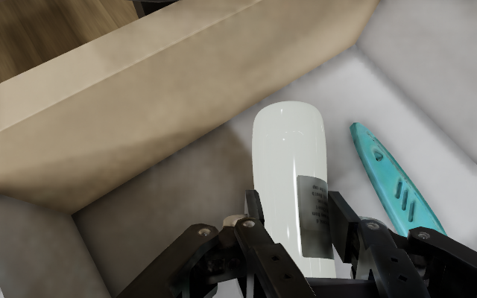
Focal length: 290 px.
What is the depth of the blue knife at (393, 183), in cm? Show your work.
Real size ≈ 2.4 cm
Opposite edges: (377, 195), (406, 174)
Size in the image = √((406 − 377)² + (195 − 174)²) = 36 px
Distance = focal length × real size / size in the image = 290 × 2.4 / 36 = 19.3 cm
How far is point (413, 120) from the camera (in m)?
0.22
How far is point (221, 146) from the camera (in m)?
0.20
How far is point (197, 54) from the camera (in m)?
0.13
